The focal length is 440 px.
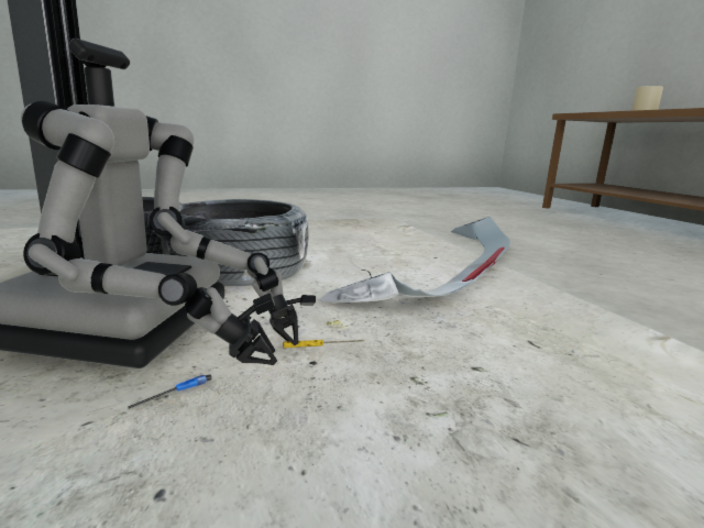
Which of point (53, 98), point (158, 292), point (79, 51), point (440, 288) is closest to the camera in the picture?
point (158, 292)

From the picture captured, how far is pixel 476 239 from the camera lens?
8.853 feet

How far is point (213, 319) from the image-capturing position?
0.907m

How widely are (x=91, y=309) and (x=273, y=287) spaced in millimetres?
449

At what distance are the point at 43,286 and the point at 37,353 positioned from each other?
0.557 ft

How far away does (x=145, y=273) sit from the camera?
2.919 ft

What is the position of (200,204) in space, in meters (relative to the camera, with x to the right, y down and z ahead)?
(-0.710, -0.281, 2.012)

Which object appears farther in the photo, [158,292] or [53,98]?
[53,98]

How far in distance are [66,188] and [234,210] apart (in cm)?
130.3

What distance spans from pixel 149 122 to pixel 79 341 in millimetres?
627

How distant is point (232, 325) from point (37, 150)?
722 mm

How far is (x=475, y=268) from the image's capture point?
197.0 centimetres

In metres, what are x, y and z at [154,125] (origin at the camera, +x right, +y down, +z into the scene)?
(-0.569, -0.397, 1.228)

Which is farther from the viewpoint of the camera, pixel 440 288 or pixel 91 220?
pixel 440 288

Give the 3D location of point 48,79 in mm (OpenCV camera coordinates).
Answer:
(-741, -451, 1032)

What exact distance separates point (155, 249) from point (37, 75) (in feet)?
3.217

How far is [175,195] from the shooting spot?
122.6 cm

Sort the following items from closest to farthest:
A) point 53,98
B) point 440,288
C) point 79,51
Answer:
point 79,51, point 53,98, point 440,288

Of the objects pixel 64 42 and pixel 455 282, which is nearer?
pixel 64 42

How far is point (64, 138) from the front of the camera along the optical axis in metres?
0.898

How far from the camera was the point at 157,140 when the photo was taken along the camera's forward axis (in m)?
1.231

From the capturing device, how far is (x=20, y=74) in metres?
1.037

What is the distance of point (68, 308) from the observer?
99.5 centimetres
